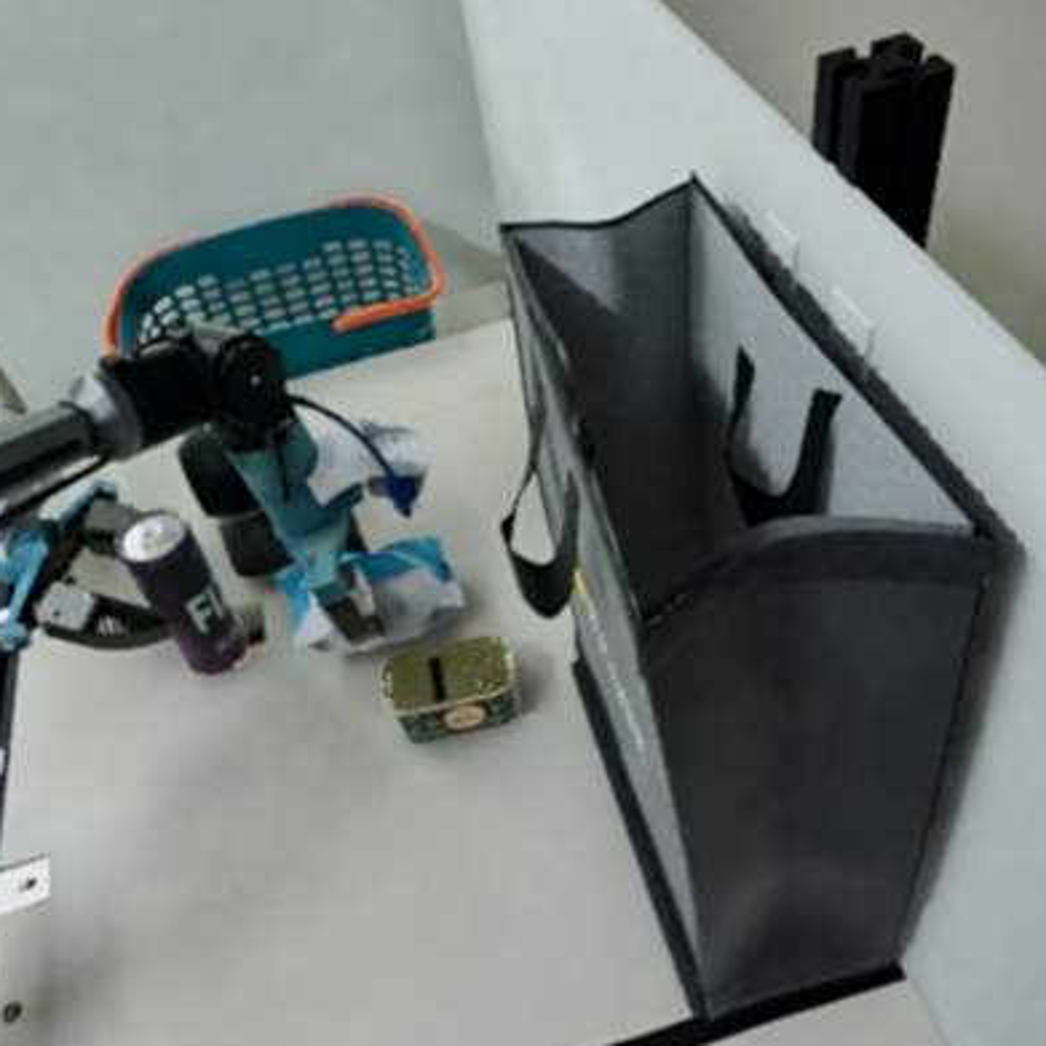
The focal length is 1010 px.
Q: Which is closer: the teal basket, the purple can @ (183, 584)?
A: The purple can.
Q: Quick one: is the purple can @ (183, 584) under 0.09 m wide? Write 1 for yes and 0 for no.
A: 1
